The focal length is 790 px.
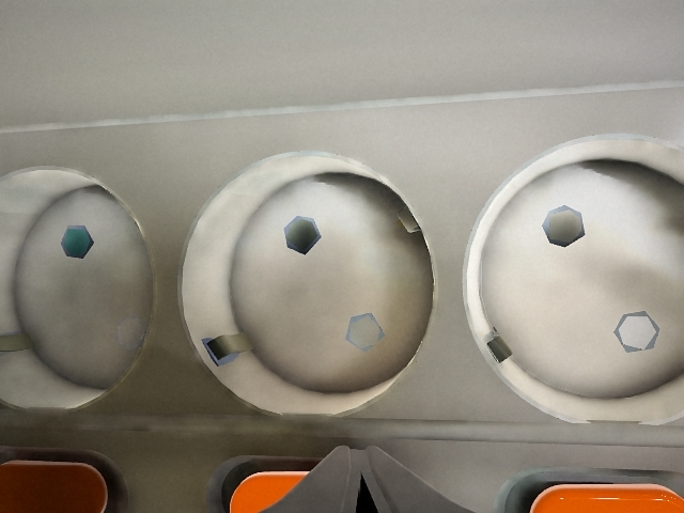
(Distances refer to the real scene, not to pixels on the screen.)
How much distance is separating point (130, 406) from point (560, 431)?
0.06 meters

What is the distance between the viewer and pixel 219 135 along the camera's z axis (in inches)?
4.52

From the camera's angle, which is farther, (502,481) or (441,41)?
(441,41)

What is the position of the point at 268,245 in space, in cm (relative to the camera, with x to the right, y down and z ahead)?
(-1.2, -0.2, 13.2)

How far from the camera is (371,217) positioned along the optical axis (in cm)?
12.8

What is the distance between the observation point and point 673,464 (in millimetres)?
101

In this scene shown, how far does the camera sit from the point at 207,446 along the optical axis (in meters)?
0.12

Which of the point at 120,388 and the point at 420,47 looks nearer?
the point at 120,388

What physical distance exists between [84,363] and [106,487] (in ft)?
0.09

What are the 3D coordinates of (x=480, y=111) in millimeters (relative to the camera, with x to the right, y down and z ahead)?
(19, -19, 106)

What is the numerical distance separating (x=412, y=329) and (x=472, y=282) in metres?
0.02

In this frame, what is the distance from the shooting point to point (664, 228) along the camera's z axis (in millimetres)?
117

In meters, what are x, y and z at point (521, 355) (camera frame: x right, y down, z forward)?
(0.028, 0.015, 0.122)

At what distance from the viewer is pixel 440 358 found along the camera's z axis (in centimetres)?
10.7

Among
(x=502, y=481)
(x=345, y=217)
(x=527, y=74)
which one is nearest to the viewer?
(x=502, y=481)

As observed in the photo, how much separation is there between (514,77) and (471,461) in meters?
0.08

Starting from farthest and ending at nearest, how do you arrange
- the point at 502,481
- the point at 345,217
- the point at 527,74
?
the point at 527,74 → the point at 345,217 → the point at 502,481

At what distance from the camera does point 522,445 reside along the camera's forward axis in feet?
0.34

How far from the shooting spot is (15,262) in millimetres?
143

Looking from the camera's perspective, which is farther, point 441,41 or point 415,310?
point 441,41

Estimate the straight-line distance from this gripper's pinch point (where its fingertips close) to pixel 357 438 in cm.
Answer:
0.8

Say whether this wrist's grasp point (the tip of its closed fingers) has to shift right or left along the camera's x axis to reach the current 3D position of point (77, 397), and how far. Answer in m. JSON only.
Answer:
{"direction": "left", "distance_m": 0.046}

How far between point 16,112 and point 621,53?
0.13 m

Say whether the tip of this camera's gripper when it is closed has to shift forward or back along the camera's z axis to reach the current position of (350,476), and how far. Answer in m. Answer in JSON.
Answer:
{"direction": "back", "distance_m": 0.025}

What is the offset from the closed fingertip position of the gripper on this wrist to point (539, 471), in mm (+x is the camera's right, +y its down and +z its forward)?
(25, 1, 3)

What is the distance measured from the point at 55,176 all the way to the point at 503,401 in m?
0.08

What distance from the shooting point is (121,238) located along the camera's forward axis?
138 mm
